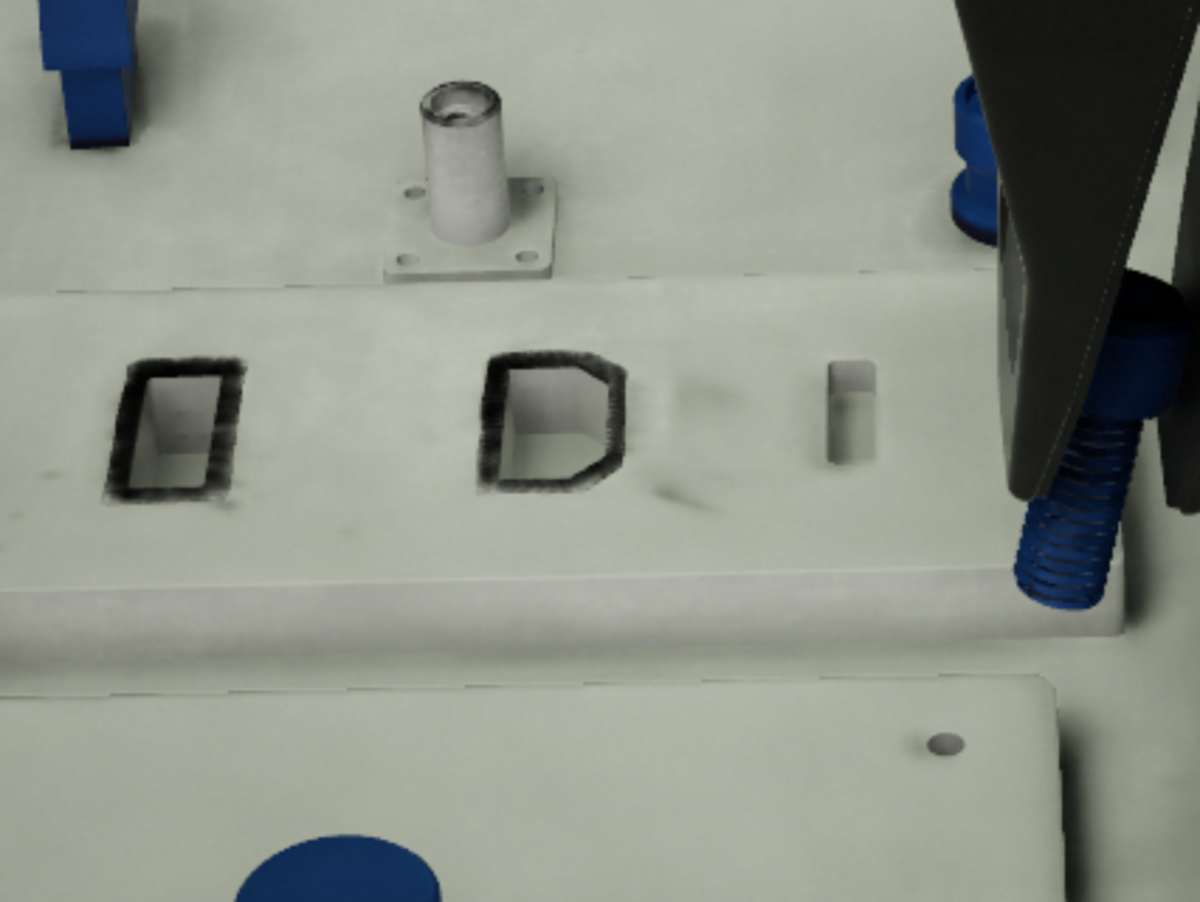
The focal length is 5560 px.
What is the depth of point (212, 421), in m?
0.552
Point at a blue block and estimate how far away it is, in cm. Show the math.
Location: (97, 94)
Edges: (39, 18), (138, 18)
Apparent span = 138 − 39 = 99 px
Real span ≈ 1.1 cm
Depth = focal length × real span ÷ apparent span = 5560 × 1.1 ÷ 99 = 61.8 cm
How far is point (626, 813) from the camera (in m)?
0.492
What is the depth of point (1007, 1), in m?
0.407
